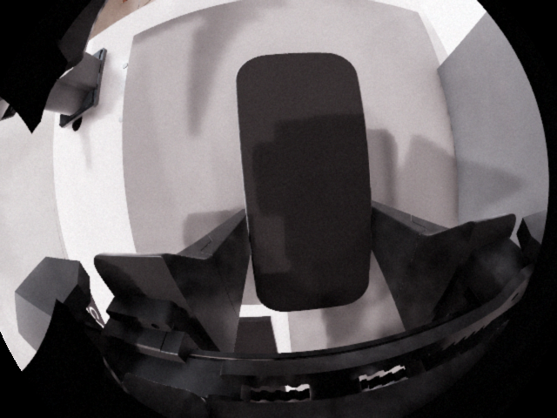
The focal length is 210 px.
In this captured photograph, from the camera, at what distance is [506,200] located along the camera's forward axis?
0.067m

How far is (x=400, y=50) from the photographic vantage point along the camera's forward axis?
10.1 centimetres

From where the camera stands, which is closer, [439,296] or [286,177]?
[439,296]

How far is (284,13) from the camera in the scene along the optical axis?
101 mm

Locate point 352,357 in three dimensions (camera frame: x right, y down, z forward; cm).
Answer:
(1.3, 2.5, 2.8)

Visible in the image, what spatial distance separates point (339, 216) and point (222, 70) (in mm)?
112

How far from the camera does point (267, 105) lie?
0.081 m

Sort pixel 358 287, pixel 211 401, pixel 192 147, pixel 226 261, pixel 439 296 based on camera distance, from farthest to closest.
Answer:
pixel 192 147
pixel 358 287
pixel 226 261
pixel 439 296
pixel 211 401

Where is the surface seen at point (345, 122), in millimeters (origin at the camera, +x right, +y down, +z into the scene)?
(29, -37, 82)

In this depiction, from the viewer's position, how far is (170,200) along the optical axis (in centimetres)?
12.2

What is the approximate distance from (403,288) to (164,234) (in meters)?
0.139

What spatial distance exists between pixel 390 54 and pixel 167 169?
170 mm

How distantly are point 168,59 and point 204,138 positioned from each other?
7.2cm

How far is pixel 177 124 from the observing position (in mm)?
115

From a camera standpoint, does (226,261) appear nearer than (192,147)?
Yes

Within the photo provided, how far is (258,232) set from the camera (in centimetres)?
9.0

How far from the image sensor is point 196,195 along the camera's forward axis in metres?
0.121
